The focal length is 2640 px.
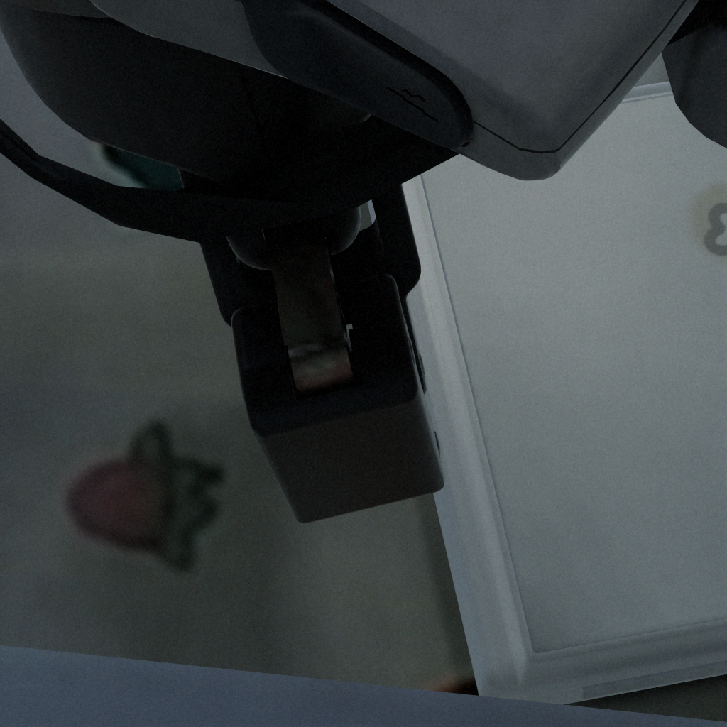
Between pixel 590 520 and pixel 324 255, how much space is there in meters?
0.148

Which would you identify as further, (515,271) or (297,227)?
(515,271)

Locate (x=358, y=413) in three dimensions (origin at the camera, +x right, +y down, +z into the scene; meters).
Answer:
(-0.001, 0.008, 0.411)

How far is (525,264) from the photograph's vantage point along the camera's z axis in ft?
1.878

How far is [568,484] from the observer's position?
0.550 meters

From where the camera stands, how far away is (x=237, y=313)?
0.420 meters

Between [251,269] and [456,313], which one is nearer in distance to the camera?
[251,269]

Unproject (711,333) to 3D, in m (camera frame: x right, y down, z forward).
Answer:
(0.075, -0.006, 0.566)

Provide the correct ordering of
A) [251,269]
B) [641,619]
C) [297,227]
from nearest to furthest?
[297,227], [251,269], [641,619]

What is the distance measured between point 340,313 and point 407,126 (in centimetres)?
9.3

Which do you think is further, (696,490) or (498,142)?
(696,490)

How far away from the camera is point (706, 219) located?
0.578 meters

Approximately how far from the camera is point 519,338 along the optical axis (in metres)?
0.565

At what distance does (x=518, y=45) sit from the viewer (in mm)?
311

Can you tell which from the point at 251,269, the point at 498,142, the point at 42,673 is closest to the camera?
the point at 42,673

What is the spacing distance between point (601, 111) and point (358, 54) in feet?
0.099

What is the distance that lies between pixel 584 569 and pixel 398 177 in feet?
0.569

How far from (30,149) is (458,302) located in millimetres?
151

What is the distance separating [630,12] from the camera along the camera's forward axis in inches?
12.39

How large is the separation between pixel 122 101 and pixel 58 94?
16mm

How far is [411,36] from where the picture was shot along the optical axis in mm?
310

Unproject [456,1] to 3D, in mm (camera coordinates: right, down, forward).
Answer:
(11, -43, 311)

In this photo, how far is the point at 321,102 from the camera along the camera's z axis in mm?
393
